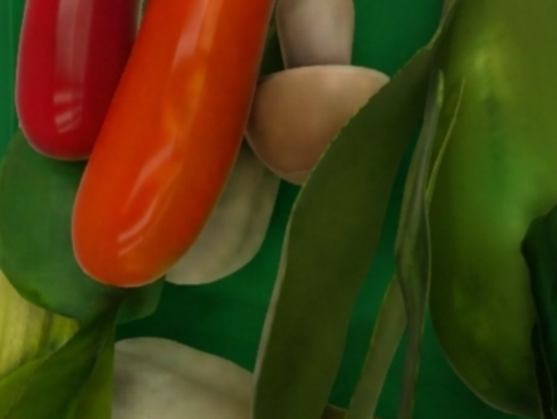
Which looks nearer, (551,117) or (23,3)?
(551,117)

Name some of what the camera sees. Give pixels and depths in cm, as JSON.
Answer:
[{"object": "orange vegetable", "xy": [150, 179], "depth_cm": 17.7}]

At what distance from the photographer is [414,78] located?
0.602ft

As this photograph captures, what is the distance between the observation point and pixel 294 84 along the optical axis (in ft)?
0.638

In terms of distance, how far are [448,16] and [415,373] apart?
0.337 feet

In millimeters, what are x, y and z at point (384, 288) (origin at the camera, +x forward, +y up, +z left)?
(248, -31, -41)

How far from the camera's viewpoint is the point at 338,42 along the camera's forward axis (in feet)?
0.698

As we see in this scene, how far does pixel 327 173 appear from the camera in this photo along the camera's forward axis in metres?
0.173

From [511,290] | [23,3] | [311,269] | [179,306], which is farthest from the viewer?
[179,306]

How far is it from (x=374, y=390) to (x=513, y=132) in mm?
71

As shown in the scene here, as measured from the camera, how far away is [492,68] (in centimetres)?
16.4

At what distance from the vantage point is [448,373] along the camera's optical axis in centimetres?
23.7

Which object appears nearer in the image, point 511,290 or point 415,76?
point 511,290

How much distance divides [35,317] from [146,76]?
101 mm

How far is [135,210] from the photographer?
178 mm

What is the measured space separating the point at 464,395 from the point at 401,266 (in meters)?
0.115

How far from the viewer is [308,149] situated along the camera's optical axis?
19.8 centimetres

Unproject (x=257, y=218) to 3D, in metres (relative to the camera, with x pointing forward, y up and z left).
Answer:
(0.237, -0.003, 0.008)
